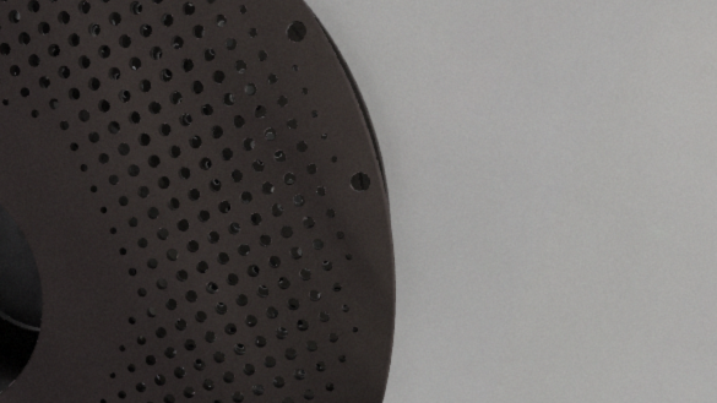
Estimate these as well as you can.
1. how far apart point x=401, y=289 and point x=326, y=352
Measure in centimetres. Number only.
6.9
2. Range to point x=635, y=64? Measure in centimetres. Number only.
21.4
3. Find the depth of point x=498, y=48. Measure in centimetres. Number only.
21.4
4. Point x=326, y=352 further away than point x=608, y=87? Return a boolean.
false
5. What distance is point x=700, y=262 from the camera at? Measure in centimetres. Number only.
22.0
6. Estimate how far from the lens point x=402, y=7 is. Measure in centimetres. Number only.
21.3
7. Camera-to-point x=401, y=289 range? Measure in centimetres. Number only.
22.3
